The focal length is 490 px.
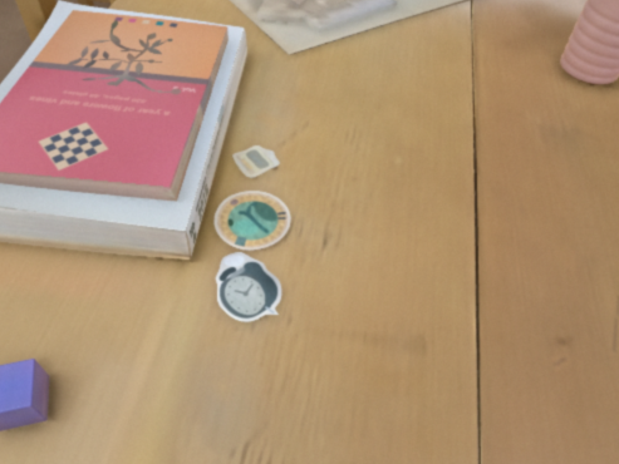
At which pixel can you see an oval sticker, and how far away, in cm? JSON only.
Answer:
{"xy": [254, 223], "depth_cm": 40.2}

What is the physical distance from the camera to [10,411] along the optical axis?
273mm

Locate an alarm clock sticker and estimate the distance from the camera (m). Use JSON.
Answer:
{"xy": [240, 279], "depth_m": 0.368}

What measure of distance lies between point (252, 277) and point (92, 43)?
0.28 meters

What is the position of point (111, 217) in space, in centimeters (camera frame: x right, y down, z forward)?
(-14.6, -1.1, 35.3)

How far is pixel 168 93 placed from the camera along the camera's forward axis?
1.369 feet

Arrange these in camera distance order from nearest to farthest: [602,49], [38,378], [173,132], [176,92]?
[38,378], [173,132], [176,92], [602,49]

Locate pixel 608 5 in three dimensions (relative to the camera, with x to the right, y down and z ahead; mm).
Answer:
(296, -225, 499)

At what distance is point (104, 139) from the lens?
0.38m

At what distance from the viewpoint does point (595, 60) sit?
53.9 centimetres

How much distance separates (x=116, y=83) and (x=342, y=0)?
33.5cm

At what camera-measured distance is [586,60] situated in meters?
0.54

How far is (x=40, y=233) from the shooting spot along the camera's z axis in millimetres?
363

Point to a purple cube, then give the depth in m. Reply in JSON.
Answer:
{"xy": [10, 384], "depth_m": 0.280}

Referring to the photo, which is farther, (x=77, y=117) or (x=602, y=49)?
(x=602, y=49)

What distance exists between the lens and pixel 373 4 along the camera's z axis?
62.3 cm

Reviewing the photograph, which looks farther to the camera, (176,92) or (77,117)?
(176,92)

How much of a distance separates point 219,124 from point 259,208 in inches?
3.46

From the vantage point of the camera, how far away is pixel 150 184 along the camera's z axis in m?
0.35

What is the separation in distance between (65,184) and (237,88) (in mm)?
217
